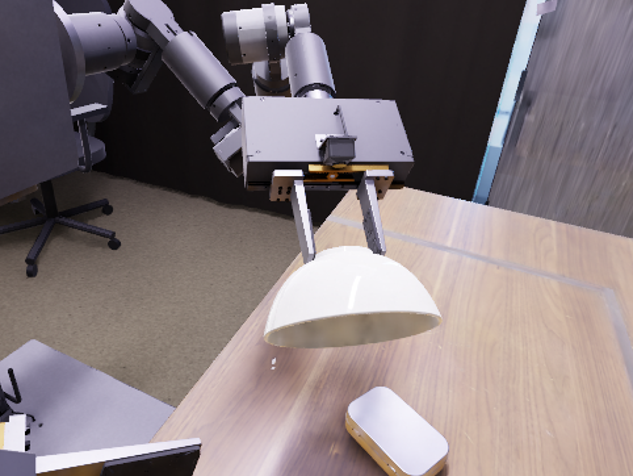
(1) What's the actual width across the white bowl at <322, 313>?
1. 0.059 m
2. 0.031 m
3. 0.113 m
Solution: 3
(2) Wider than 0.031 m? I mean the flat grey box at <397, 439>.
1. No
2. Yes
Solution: 2
